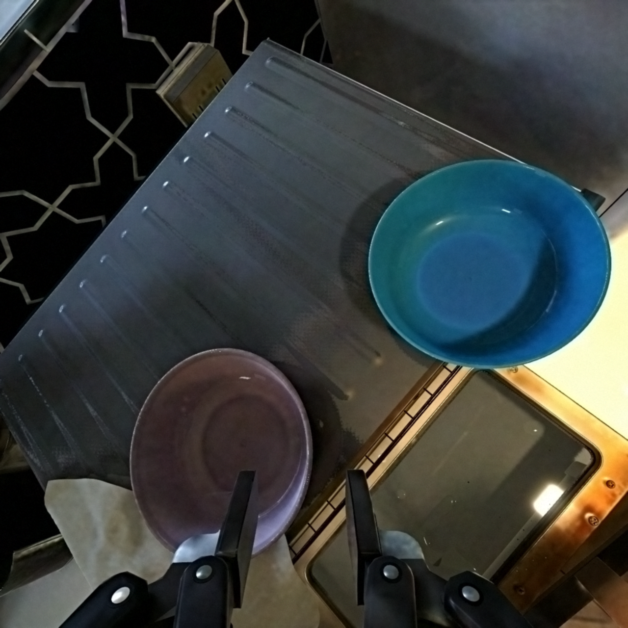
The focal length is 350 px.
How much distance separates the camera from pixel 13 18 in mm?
303

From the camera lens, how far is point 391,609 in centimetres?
8.3

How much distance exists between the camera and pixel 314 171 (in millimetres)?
273

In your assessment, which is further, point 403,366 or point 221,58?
point 221,58

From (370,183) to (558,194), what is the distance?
11.8cm

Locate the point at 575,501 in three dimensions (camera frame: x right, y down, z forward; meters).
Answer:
(0.247, 0.177, 0.333)

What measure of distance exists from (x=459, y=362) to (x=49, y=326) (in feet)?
1.11

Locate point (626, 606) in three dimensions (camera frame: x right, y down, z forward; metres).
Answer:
(0.704, 0.658, 0.794)

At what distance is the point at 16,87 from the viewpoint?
0.32 metres

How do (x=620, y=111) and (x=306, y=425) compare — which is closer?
(x=306, y=425)

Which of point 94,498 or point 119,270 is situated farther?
point 119,270

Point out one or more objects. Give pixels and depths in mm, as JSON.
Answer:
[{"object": "blue bowl", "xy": [484, 256], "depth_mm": 220}]

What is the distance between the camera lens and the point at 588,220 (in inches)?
7.01

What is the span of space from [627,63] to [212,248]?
303 millimetres

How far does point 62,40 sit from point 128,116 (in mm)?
85

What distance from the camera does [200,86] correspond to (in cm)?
40.7

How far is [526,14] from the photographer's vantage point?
0.797 feet

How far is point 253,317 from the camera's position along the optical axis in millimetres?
259
